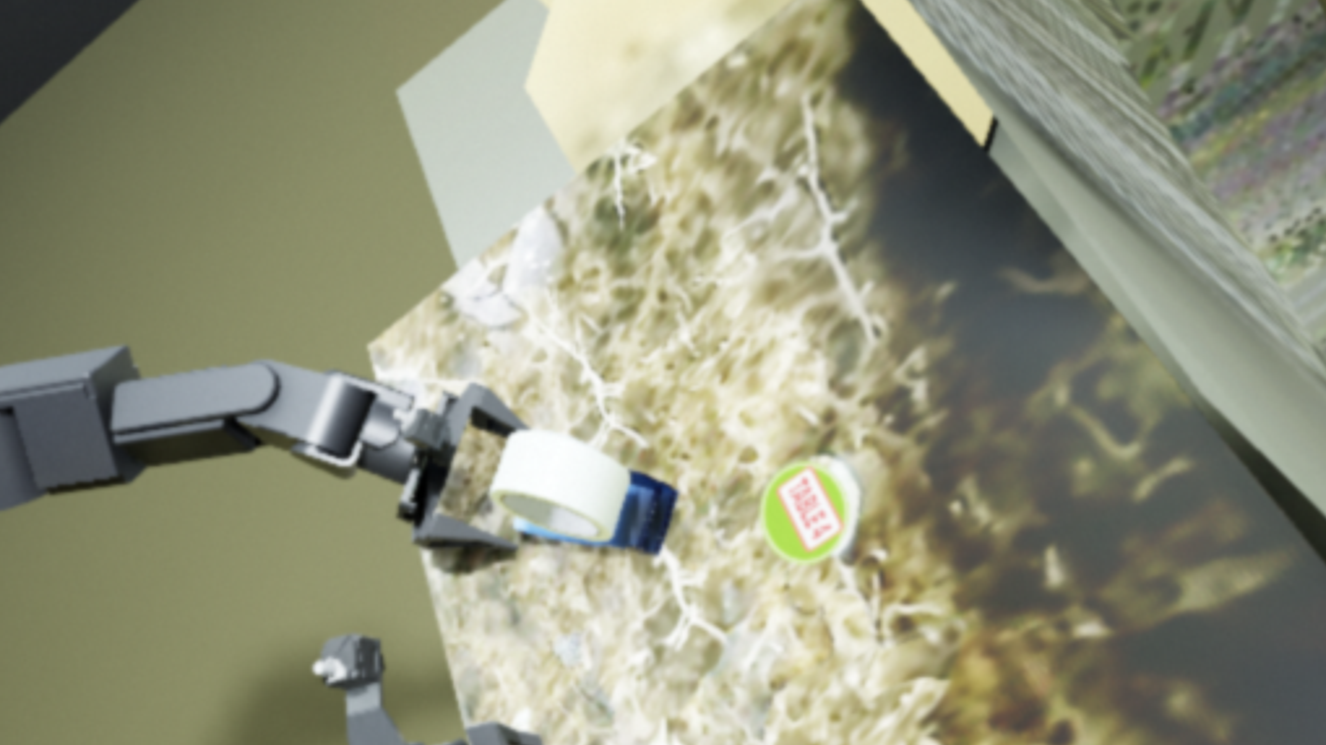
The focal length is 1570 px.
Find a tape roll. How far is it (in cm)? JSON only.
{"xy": [590, 498], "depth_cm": 116.2}
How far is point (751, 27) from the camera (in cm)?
187.5
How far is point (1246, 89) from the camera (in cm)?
80.1
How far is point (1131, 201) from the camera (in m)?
1.111
